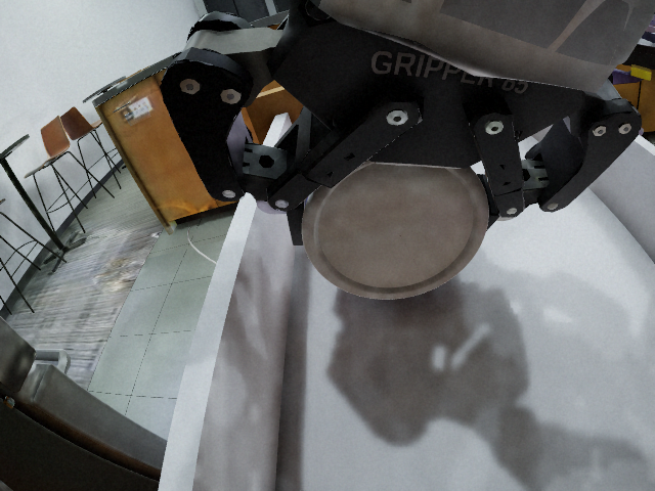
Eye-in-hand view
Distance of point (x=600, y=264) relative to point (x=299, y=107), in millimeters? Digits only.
263
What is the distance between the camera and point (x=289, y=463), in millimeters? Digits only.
114
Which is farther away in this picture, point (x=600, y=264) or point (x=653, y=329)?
point (x=600, y=264)
